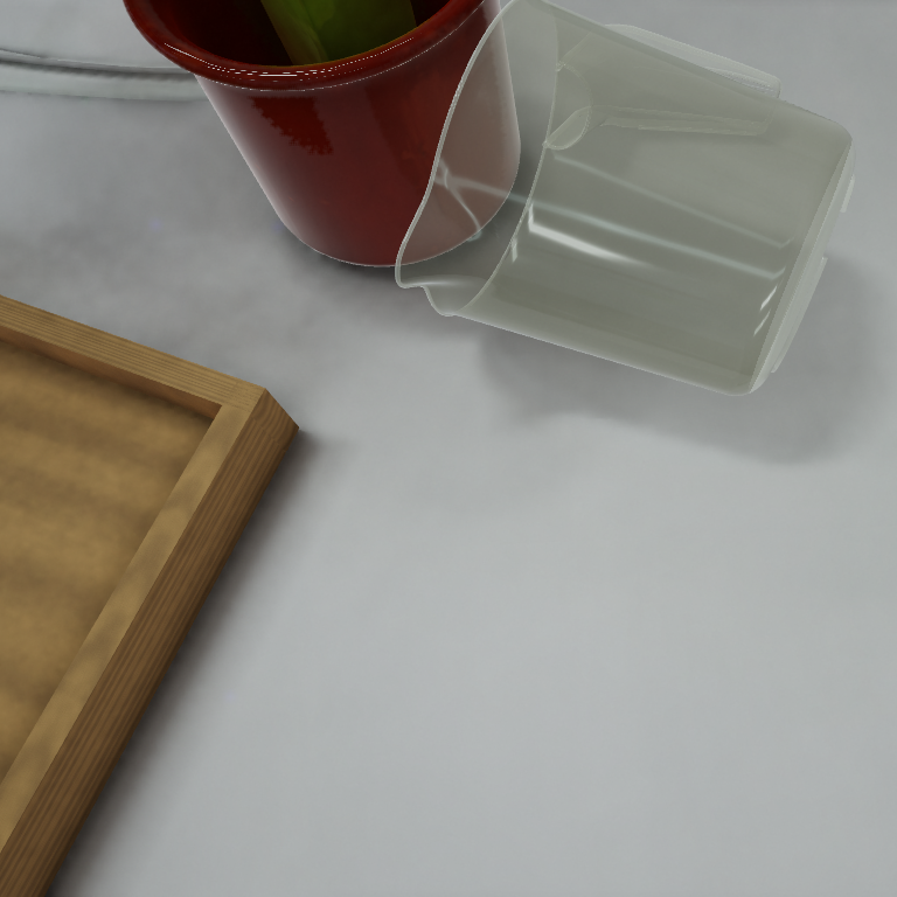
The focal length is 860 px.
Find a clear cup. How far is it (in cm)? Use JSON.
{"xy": [570, 141], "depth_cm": 18.0}
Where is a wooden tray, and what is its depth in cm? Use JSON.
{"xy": [214, 516], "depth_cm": 21.4}
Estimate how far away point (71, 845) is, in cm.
20.2
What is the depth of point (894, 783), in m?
0.198
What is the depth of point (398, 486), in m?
0.232
